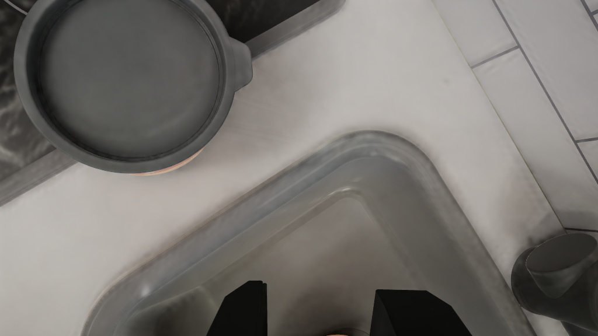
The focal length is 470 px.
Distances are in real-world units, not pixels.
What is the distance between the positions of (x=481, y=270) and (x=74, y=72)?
0.648ft

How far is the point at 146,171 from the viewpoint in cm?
14.5

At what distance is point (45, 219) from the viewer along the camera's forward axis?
0.627 ft

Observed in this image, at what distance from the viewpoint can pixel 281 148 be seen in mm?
216

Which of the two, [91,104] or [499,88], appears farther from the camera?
[499,88]

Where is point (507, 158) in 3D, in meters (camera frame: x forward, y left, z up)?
(0.244, -0.108, 0.005)

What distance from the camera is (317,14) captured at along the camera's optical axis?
0.219 metres

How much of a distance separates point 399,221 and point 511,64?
0.104 m

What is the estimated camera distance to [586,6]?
0.170 meters

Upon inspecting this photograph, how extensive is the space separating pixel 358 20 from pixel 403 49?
0.087 feet

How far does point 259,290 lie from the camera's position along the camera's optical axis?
11.7 cm

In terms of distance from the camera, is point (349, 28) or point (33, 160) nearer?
point (33, 160)

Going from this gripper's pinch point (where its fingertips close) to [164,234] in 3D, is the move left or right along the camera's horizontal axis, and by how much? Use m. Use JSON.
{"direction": "left", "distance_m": 0.064}

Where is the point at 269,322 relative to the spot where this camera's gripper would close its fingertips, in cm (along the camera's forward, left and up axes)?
(14.7, 2.4, -5.0)

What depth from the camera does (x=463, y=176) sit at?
0.238 meters

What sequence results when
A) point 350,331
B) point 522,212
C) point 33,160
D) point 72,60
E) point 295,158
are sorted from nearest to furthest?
point 72,60, point 33,160, point 295,158, point 522,212, point 350,331

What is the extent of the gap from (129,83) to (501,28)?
16.0 cm

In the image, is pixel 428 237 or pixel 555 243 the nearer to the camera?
pixel 555 243

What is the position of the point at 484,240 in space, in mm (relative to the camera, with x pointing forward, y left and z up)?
(238, -94, -37)

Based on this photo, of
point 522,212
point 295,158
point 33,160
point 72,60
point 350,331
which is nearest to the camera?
point 72,60

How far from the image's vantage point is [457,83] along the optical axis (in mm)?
240

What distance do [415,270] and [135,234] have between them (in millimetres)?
173

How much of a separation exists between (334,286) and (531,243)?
0.112 meters

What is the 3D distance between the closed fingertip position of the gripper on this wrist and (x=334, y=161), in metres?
0.099

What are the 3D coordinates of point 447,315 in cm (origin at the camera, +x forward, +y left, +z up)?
(11.2, -3.5, -3.5)

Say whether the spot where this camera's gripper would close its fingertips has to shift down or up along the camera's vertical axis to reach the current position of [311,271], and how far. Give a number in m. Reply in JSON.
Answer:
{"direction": "down", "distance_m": 0.022}

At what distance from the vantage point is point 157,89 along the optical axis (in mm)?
154
